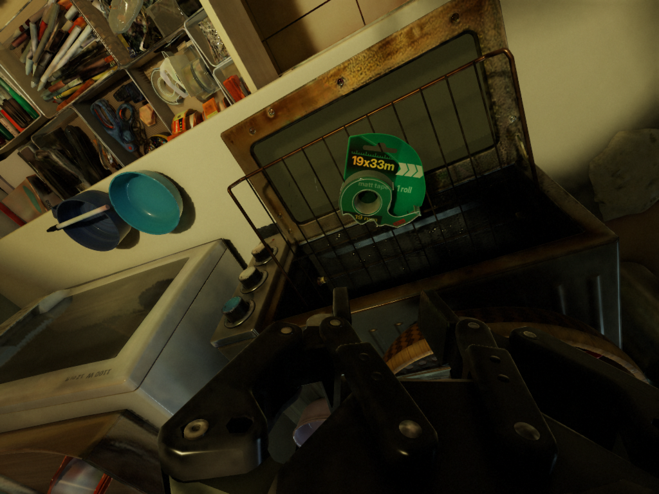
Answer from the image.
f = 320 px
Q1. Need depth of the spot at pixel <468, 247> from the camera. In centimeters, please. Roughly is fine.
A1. 48 cm

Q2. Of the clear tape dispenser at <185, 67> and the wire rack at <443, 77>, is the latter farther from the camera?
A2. No

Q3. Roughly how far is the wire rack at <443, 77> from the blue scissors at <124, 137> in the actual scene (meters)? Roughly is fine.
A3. 0.69 m

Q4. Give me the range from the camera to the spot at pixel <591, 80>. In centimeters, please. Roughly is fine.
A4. 40 cm

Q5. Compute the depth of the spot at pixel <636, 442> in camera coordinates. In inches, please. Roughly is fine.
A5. 3 in

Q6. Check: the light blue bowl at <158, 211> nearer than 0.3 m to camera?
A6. No

